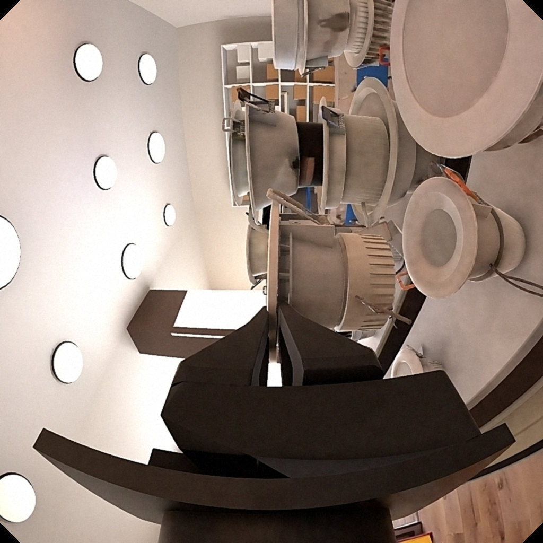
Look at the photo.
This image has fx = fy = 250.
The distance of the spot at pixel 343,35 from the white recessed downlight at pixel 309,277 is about 29.6cm.
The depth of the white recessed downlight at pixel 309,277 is 13.2cm.
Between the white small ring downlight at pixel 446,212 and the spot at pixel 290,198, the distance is 11.5cm.
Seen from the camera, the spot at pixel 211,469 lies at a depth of 6.5cm.
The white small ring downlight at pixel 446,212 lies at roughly 15.1cm from the camera.
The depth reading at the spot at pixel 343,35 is 20.0cm.
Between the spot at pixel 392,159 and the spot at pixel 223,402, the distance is 27.6cm.
